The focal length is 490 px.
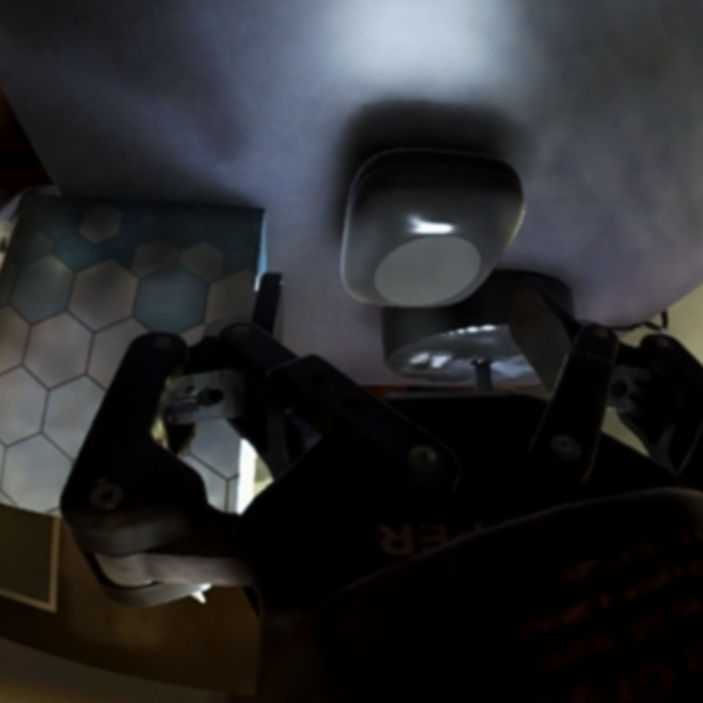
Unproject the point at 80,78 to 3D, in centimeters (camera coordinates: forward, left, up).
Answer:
(11.5, 8.3, 8.0)

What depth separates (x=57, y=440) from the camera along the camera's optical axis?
146 millimetres

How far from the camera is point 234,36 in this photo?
0.351 feet

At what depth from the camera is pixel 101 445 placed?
0.08 metres

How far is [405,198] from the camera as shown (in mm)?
138

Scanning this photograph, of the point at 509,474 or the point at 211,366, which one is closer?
the point at 509,474

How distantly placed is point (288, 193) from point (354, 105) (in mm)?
53

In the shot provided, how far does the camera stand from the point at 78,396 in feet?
0.50

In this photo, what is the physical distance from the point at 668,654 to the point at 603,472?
2.28 inches

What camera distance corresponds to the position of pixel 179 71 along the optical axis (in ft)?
0.39

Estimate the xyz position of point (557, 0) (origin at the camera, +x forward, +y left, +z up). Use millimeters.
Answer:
(94, -55, 86)

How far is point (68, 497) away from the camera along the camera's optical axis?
0.217 feet

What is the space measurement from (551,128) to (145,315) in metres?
0.16

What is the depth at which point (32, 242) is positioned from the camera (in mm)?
165

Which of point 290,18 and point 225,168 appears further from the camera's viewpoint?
point 225,168

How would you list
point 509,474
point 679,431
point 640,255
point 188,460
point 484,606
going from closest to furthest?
point 484,606
point 509,474
point 679,431
point 188,460
point 640,255

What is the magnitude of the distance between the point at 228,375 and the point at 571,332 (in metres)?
0.09

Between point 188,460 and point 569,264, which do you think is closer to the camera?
point 188,460

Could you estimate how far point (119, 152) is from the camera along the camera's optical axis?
0.495ft

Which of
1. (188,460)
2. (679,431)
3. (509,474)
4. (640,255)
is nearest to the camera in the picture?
(509,474)

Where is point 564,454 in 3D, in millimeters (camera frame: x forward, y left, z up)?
(77, -36, -19)

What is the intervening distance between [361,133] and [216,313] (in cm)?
8.1
